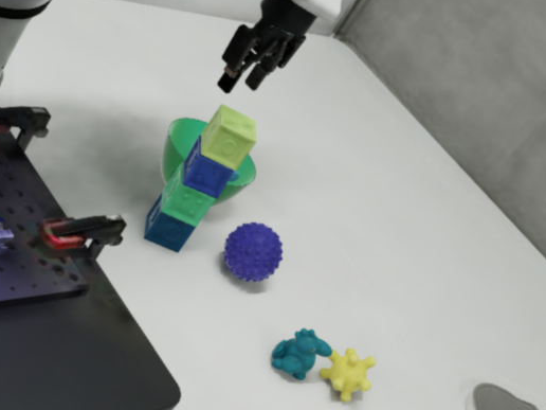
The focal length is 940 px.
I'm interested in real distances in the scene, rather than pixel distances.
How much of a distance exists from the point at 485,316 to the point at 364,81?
77.3 cm

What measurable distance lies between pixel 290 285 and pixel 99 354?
524mm

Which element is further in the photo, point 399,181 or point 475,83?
point 475,83

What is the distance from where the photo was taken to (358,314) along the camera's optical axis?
1.47 meters

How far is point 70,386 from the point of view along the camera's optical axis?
88.6cm

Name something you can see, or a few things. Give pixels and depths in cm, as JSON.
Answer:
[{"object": "teal toy", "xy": [285, 357], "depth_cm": 124.0}, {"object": "lime green block", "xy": [220, 134], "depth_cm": 121.6}, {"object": "purple ball", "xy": [258, 262], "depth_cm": 131.5}, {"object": "green cube", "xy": [187, 199], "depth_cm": 127.4}, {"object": "dark blue cube", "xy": [170, 232], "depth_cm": 130.7}]

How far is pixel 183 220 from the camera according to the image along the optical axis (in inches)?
50.86

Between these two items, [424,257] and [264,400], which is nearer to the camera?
[264,400]

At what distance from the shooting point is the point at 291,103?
6.323ft

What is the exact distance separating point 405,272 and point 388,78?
785mm

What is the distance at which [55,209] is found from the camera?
1.07 metres

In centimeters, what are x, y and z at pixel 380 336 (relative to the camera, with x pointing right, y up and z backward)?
(16.6, -20.3, -145.2)

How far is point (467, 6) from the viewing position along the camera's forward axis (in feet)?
7.08

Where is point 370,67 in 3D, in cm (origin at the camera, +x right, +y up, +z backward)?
(24.4, 34.3, -234.0)

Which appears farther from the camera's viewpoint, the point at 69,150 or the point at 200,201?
the point at 69,150

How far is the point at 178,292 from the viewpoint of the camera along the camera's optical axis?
4.137 feet

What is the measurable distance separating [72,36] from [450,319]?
2.678ft

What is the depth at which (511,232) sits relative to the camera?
2.05 m
